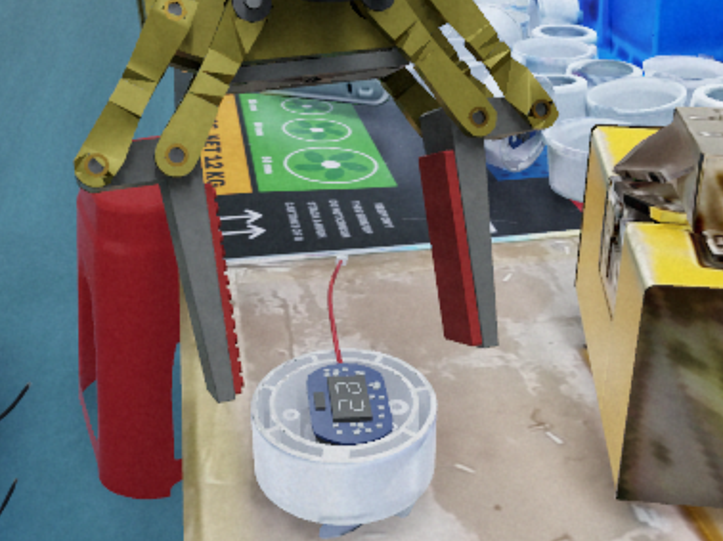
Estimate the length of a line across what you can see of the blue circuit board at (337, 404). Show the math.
Physical size ≈ 2.3 cm
Edges: (309, 408), (388, 399)
Size in the image = √((388 − 309)² + (408 − 399)²) = 80 px
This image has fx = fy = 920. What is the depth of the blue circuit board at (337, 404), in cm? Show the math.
Depth = focal length × physical size / size in the image = 920 × 2.3 / 80 = 26.4 cm
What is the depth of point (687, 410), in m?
0.244
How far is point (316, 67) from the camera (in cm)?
24.9
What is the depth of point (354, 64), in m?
0.252
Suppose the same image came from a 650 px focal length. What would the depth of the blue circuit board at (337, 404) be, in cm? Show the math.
Depth = focal length × physical size / size in the image = 650 × 2.3 / 80 = 18.7 cm
